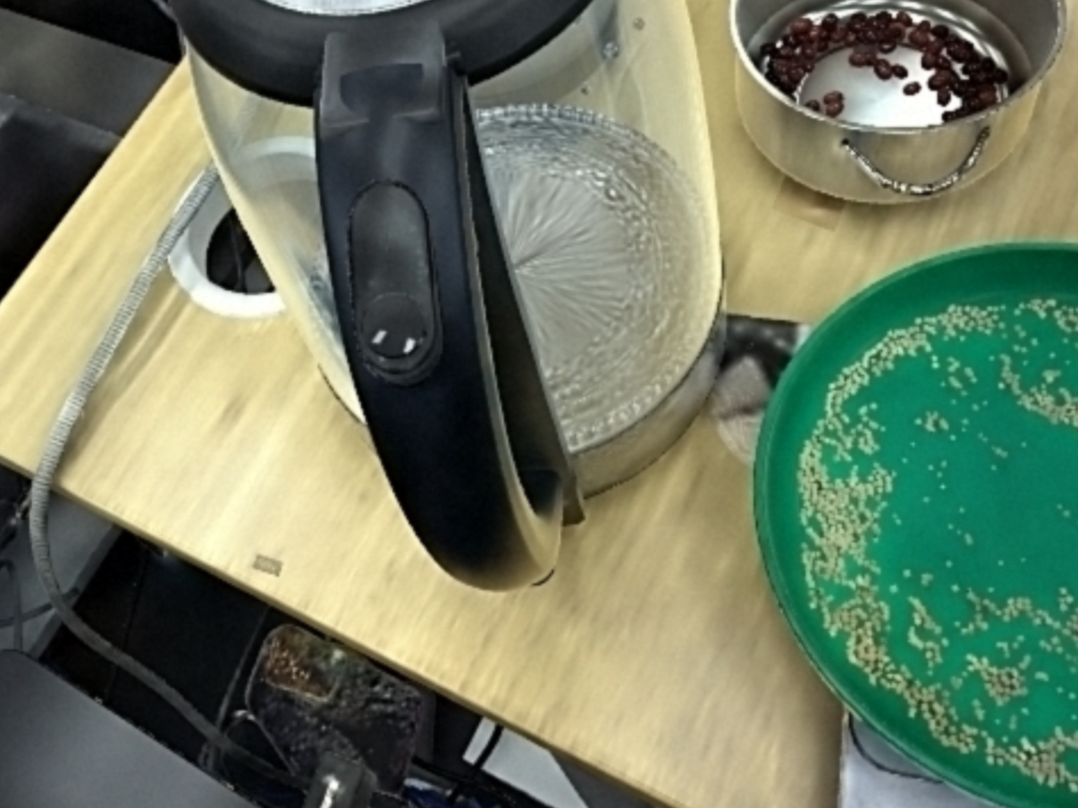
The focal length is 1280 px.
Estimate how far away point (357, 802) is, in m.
0.398
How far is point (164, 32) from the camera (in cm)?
177.8
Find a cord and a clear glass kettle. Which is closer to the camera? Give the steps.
Cord: at (125, 661), depth ~ 58.8 cm
Clear glass kettle: at (516, 275), depth ~ 34.4 cm
Comparison: 34.4 < 58.8
Closer to the camera: clear glass kettle
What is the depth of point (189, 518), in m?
0.497
